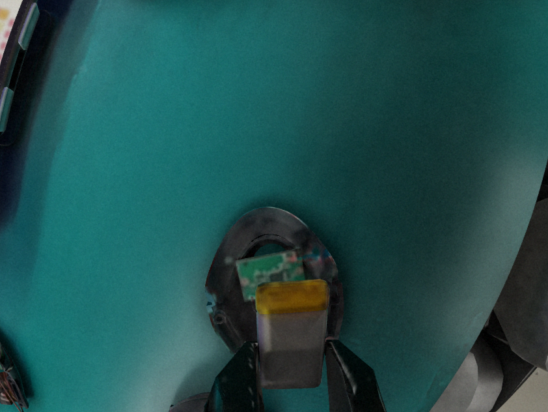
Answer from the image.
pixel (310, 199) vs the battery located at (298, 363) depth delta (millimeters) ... 46
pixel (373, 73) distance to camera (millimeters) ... 129
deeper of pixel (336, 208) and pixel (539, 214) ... pixel (539, 214)
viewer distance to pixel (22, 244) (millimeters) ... 131
